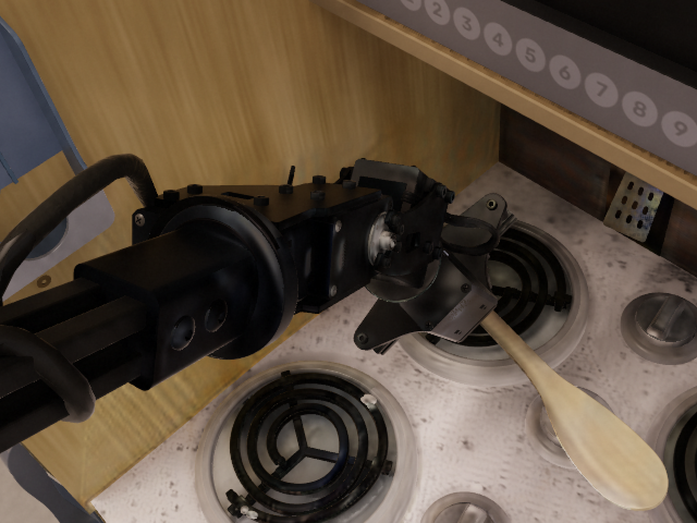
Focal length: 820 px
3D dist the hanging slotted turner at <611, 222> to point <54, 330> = 442 mm
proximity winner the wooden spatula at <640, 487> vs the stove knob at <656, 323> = the wooden spatula
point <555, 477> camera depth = 481 mm
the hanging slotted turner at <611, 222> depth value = 545 mm
